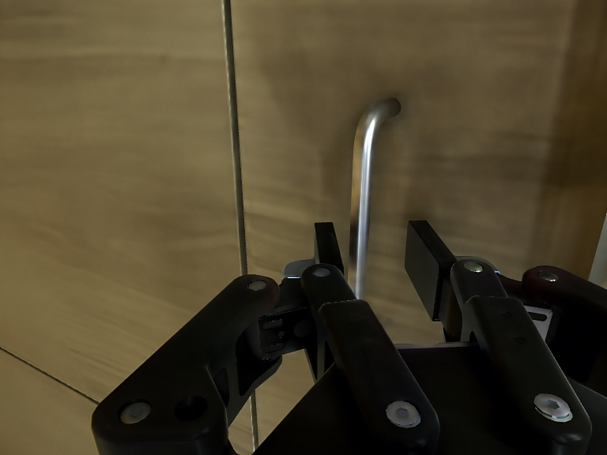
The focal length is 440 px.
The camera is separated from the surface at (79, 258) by 32.5 centimetres.
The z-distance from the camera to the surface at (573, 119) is 14.4 centimetres.
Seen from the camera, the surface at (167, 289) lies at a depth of 28.4 centimetres.
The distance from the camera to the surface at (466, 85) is 15.6 centimetres.
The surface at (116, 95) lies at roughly 24.7 centimetres from the camera.
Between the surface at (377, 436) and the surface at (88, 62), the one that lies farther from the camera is the surface at (88, 62).
